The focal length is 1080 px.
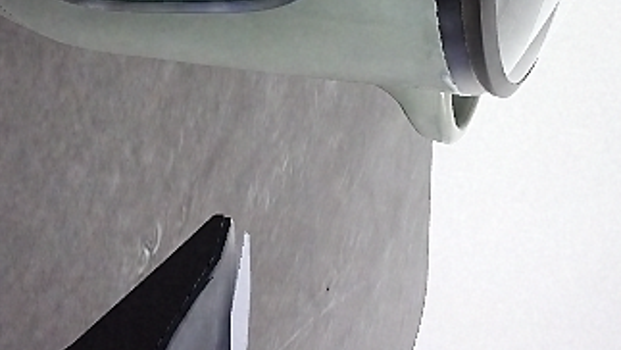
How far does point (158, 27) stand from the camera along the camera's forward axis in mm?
222

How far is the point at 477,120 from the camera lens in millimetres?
959

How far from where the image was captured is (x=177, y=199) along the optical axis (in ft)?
1.447

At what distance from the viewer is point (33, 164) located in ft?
1.081

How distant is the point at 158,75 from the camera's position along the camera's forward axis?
40.1cm

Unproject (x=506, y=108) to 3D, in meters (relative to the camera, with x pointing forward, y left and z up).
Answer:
(0.938, -0.172, 0.058)

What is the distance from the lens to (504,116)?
0.945 m

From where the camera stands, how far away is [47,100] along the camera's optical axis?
32.9cm

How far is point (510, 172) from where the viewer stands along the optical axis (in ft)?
3.246

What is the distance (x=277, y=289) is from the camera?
0.603 metres

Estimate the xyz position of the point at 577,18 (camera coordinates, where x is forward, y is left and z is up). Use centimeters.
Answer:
(84.9, -21.3, 12.5)
